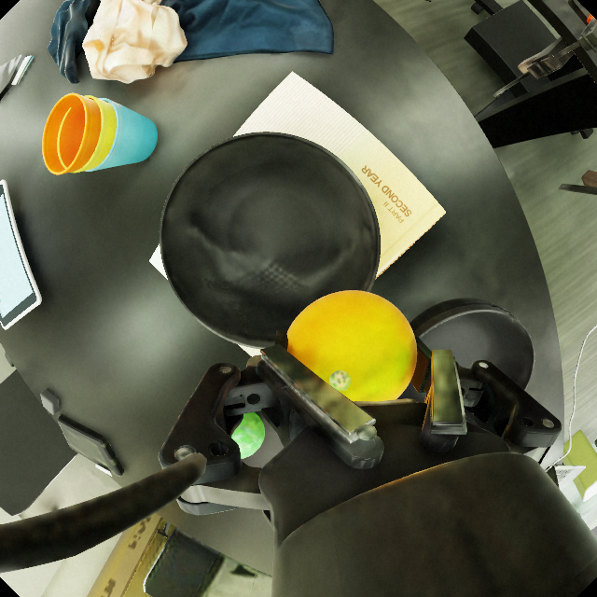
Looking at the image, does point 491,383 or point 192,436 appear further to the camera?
point 491,383

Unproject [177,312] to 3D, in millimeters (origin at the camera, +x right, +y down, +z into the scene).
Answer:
(-160, 18, 349)

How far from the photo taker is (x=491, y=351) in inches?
10.70

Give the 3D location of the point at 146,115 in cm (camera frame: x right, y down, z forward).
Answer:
(-18.5, -22.4, 25.7)

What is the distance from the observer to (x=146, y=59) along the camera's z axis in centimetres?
19.1

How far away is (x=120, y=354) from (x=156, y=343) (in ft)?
0.319

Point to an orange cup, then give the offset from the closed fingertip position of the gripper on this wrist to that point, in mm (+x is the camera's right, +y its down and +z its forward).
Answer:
(73, 154), offset (-266, -179, 30)

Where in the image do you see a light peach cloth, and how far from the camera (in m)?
(142,34), 0.172 m

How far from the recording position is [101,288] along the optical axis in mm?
361

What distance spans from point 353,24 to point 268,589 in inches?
88.19

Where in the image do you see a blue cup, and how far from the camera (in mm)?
(132,138), 217 mm

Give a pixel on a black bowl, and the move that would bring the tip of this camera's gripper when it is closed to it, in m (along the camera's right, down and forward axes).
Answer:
(281, 238), offset (-0.044, -0.080, 0.074)

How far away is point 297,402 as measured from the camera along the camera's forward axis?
89 mm

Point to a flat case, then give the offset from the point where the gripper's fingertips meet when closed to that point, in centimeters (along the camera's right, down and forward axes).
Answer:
[104, 456], offset (-55.4, 40.1, 37.6)

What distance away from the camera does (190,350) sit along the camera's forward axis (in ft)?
1.211

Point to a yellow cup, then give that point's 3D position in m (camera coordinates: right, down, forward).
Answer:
[100, 149], at (-0.178, -0.134, 0.184)

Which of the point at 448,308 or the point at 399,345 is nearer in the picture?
the point at 399,345

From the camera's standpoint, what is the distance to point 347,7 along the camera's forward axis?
0.598 feet

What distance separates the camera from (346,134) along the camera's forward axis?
20.8 centimetres

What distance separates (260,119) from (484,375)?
0.252 meters

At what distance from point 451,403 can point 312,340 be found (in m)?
0.072

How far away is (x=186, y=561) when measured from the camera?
109.9cm

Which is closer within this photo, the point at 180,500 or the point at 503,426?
the point at 180,500
